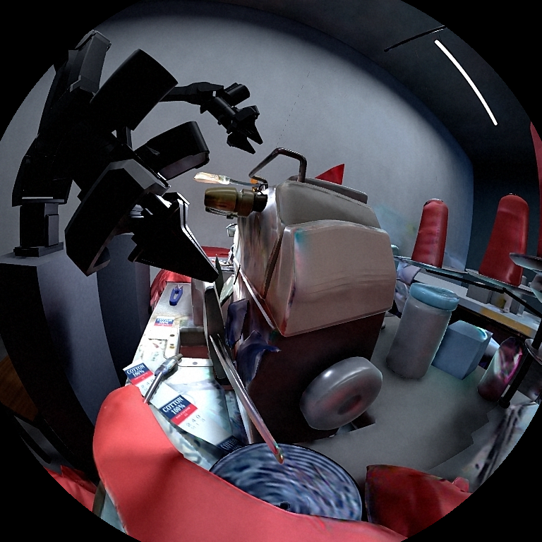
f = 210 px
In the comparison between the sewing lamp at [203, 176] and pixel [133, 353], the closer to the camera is the sewing lamp at [203, 176].
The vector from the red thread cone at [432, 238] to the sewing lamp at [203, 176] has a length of 36.1 cm.
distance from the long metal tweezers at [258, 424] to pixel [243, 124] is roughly 55.8 cm
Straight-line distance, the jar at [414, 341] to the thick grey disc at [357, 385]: 15.4 cm.
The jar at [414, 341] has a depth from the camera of 20.9 cm.
